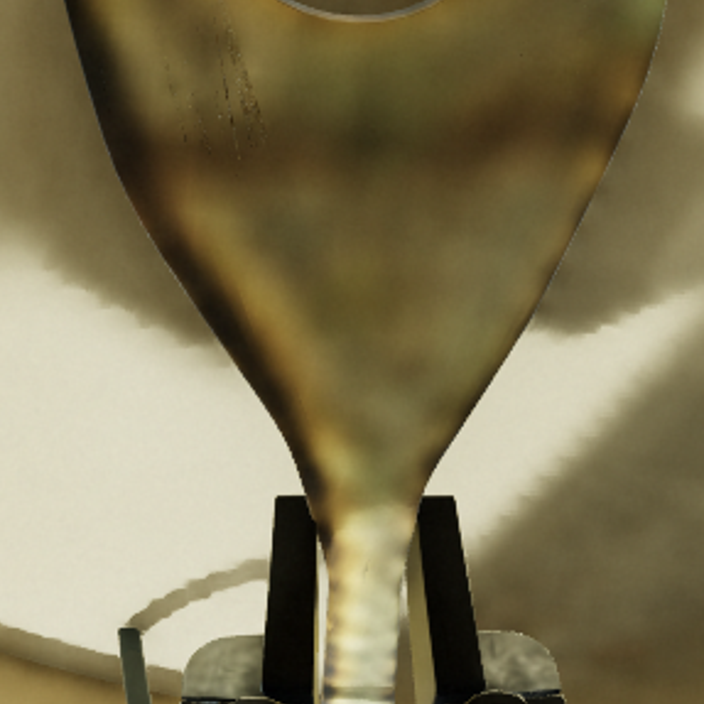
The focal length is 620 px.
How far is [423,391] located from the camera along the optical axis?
0.080m

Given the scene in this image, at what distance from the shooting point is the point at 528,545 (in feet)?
0.563

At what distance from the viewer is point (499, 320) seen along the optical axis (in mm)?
73

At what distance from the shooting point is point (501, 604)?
0.627 ft

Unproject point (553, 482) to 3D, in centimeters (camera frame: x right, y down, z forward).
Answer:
(5.3, 3.3, 15.5)

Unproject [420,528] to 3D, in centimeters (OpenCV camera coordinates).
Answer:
(1.1, 2.8, 9.7)

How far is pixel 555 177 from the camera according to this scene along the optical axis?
6.2 centimetres

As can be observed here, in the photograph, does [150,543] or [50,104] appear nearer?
[50,104]

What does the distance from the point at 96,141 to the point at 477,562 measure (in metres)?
0.150

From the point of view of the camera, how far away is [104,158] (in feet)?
0.327

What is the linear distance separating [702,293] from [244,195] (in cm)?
10.6

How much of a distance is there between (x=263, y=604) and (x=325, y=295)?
5.64 inches

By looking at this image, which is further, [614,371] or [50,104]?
[614,371]

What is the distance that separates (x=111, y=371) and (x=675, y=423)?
13.6 centimetres

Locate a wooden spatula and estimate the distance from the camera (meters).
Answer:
(337, 163), 0.061 meters

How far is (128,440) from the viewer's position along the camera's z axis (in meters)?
0.138

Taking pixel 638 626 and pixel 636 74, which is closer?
pixel 636 74

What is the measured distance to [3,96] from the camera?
3.55 inches
